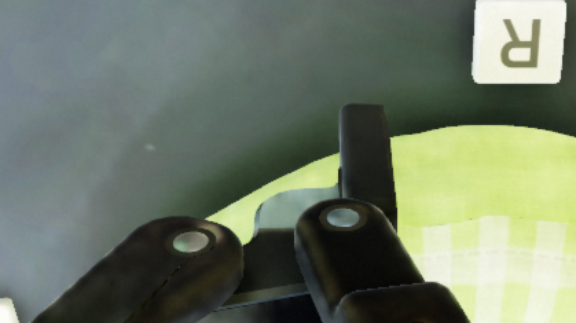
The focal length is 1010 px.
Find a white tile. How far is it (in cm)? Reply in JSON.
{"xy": [503, 41], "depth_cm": 21.5}
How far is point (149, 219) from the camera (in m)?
0.237
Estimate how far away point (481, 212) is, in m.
0.192
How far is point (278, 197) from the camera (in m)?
0.141
